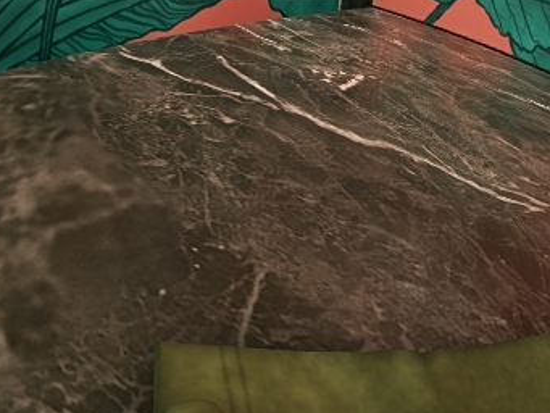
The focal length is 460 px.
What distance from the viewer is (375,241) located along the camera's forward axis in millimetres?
170

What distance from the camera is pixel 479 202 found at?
20.1cm

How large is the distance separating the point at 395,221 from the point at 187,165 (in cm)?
9.0

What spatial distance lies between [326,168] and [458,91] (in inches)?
6.88

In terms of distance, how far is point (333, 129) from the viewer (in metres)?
0.24

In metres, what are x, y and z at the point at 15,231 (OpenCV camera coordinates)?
(-0.090, 0.011, 0.142)

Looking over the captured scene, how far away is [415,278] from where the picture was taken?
6.17 inches

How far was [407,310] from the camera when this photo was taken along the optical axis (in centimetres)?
14.4

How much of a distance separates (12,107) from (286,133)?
0.15 m

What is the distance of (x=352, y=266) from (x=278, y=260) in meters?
0.03

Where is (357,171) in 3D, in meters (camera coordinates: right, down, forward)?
(0.038, -0.015, 0.208)

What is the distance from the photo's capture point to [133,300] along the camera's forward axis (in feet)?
0.43

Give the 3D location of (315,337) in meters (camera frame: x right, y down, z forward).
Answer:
(0.013, 0.038, 0.131)

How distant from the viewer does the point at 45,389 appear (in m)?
0.10

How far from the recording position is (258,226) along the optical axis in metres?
0.17

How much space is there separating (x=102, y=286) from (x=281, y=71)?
0.21m

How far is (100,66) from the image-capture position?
0.893ft

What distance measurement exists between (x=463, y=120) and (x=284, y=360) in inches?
8.86
